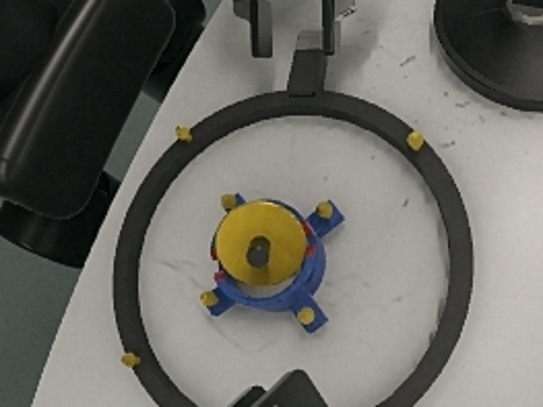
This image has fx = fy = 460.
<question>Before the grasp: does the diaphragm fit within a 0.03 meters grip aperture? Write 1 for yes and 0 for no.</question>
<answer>0</answer>
